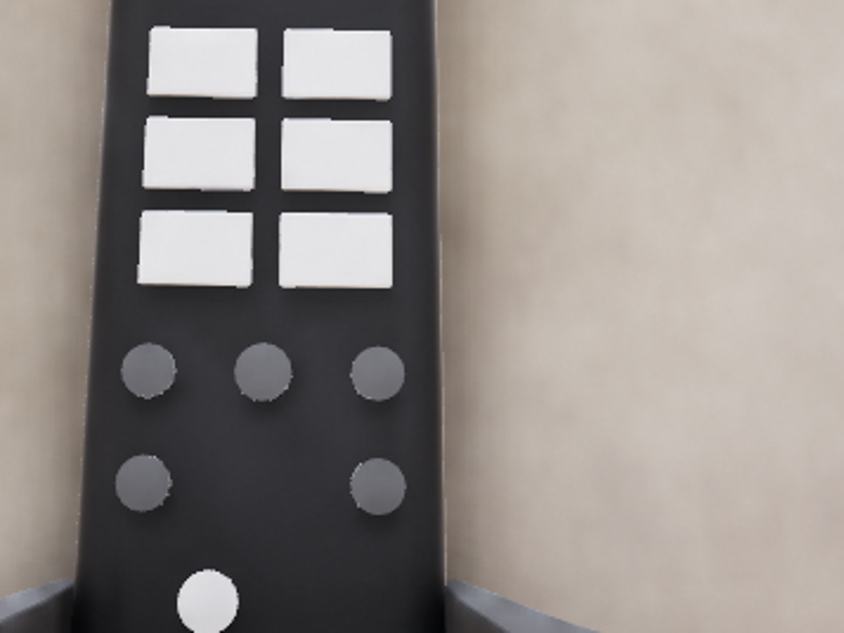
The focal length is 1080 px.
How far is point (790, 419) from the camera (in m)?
0.138
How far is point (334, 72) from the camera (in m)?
0.121
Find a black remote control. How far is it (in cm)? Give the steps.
Position in the image: (228, 483)
Endpoints: (89, 310), (441, 310)
Size in the image = 441 - 89 = 352 px
True size: about 3.8 cm
Distance from the camera = focal length * true size / size in the image = 1080 * 3.8 / 352 = 11.7 cm
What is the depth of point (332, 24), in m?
0.123
